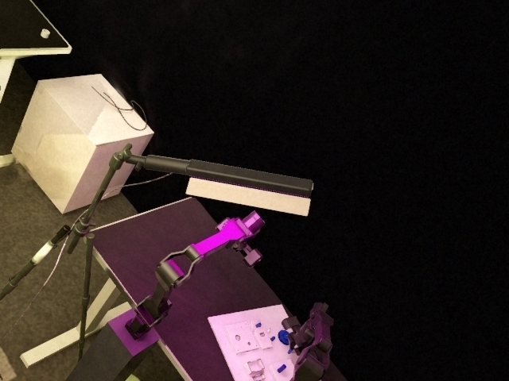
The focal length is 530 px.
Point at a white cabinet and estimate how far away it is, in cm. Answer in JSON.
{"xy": [64, 113], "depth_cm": 270.8}
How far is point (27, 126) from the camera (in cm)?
290.1
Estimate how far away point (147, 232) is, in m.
2.06
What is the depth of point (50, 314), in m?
2.55
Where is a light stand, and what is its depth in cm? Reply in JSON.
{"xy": [209, 171], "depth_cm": 152.2}
